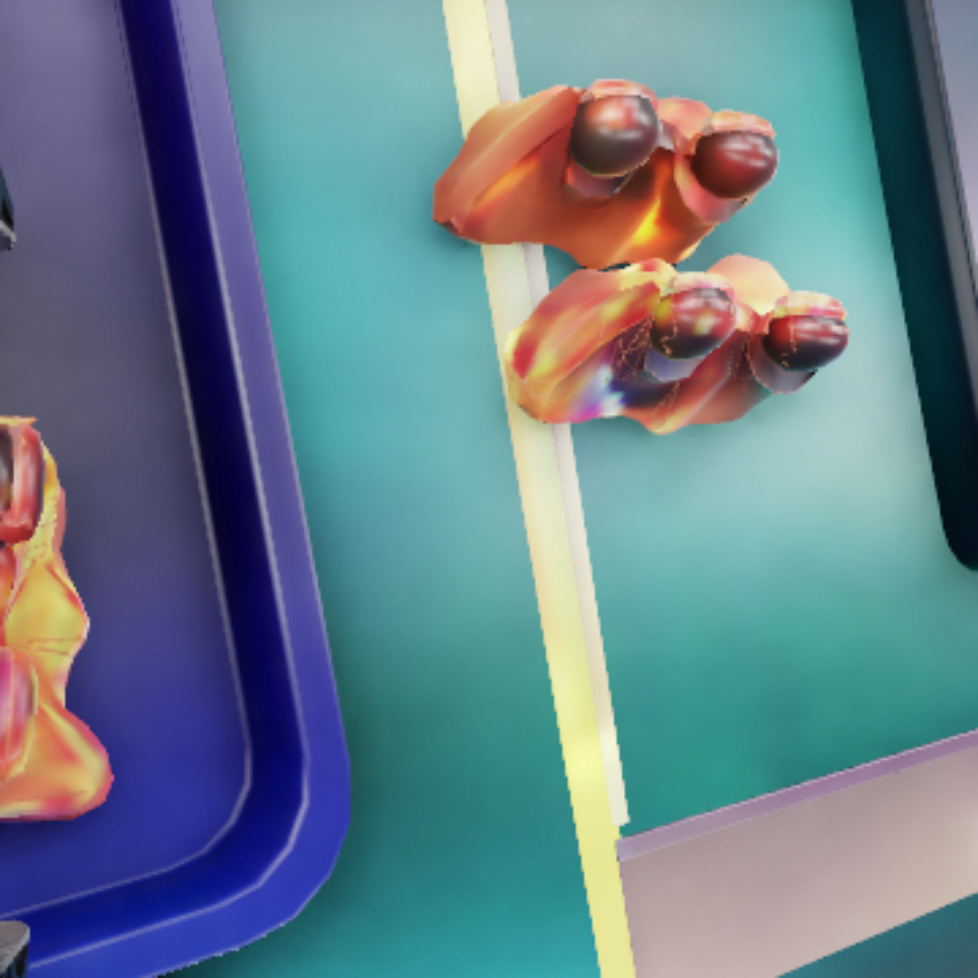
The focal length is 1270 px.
gripper advance to level with the spot at pixel (743, 721):
5 in
the spot at pixel (129, 202) from gripper fingertips:
3 in
wrist-cam fingertip alignment to the spot at pixel (743, 721):
right: 4 in, down: 1 in
